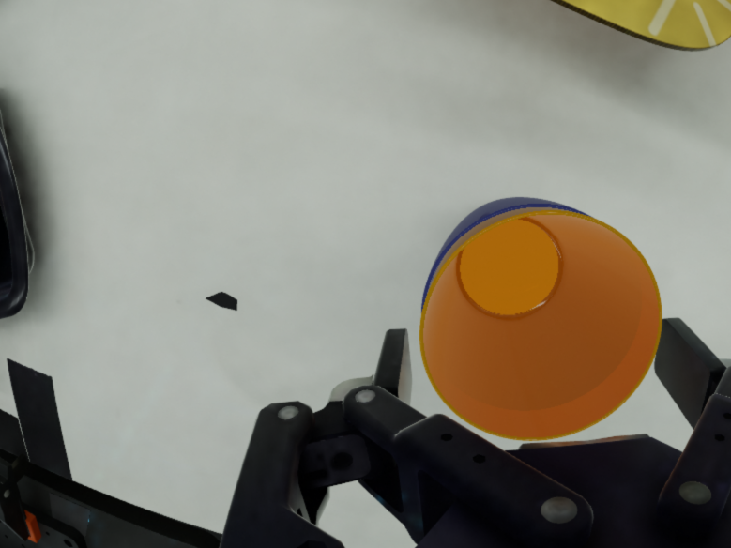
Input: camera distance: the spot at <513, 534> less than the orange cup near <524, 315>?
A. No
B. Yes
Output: B
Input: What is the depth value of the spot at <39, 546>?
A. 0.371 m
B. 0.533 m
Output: A
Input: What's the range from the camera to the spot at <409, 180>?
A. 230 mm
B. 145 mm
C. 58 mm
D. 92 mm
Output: A
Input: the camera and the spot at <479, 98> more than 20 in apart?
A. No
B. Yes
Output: A
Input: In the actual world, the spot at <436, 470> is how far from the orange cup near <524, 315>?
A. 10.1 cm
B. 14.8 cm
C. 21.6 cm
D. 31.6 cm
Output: B
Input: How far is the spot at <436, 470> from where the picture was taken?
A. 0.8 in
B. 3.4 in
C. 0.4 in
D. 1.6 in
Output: B
